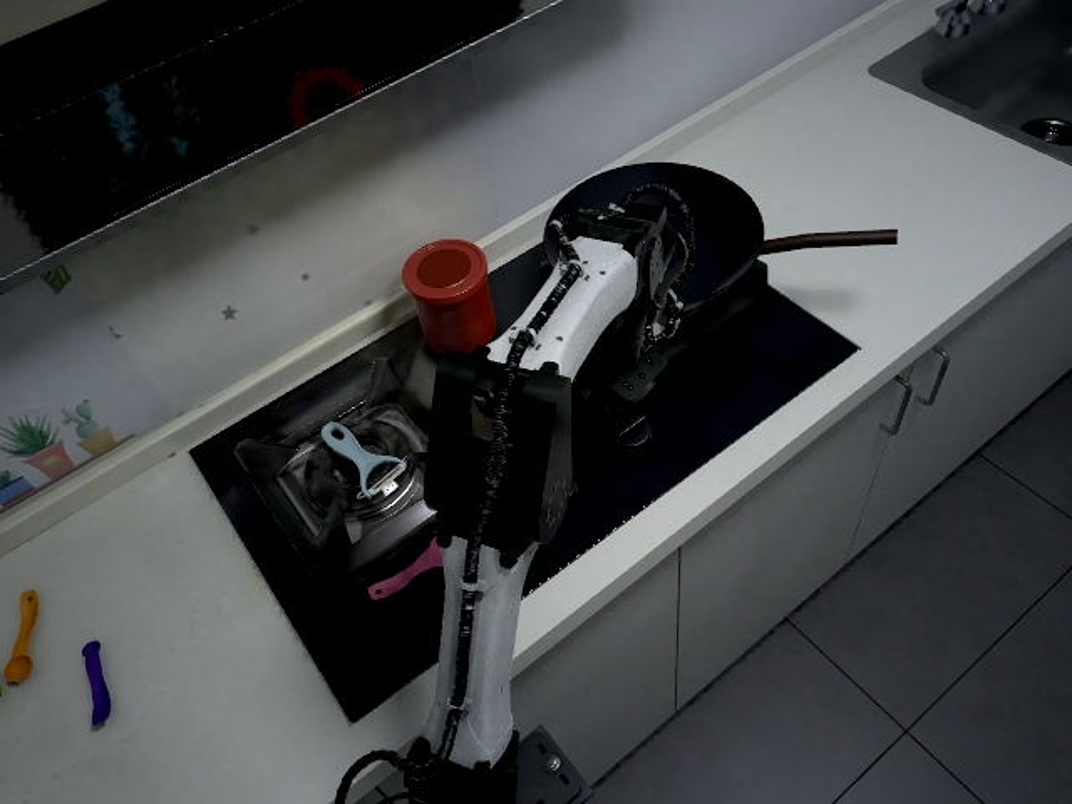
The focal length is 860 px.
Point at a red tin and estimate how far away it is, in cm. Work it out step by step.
Position in the image: (446, 268)
Endpoints: (413, 302), (489, 291)
Size in pixels = sqrt((489 - 413)**2 + (302 - 291)**2) = 77 px
Actual size ~ 9.6 cm
Distance = focal length * actual size / size in pixels = 860 * 9.6 / 77 = 107.2 cm
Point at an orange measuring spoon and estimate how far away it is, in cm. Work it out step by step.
Position in the image: (20, 672)
Endpoints: (15, 681), (36, 591)
Size in pixels = sqrt((36 - 15)**2 + (681 - 591)**2) = 92 px
Actual size ~ 10.2 cm
Distance = focal length * actual size / size in pixels = 860 * 10.2 / 92 = 95.3 cm
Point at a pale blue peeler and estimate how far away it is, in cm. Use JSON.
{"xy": [365, 459], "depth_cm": 101.5}
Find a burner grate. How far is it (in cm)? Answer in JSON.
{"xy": [342, 560], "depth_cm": 95.1}
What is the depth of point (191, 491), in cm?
107.5
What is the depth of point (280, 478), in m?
1.057
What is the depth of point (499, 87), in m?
1.112
